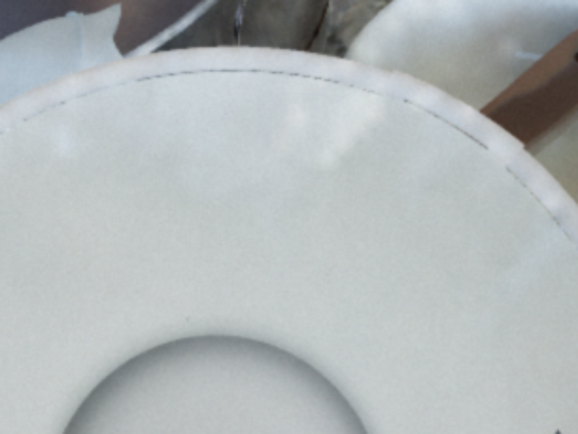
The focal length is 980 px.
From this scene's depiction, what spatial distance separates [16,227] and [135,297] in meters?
0.048

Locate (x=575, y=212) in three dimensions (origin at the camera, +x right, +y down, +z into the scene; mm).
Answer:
(27, -1, 97)

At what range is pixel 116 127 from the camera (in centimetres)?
10.8

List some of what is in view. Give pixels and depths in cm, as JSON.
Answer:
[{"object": "wooden handled utensil", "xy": [569, 87], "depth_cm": 32.9}]

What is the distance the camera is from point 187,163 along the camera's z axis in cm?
12.2

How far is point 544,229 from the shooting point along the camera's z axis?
10.1 centimetres

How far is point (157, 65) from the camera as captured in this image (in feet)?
0.326

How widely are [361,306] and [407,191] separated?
4.1 centimetres

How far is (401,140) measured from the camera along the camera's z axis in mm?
109

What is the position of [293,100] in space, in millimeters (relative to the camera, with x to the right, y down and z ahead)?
(0, -13, 107)

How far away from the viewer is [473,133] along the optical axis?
100 millimetres

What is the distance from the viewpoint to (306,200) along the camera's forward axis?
132 mm

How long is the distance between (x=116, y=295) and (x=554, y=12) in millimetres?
260

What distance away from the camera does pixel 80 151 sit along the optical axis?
110 millimetres
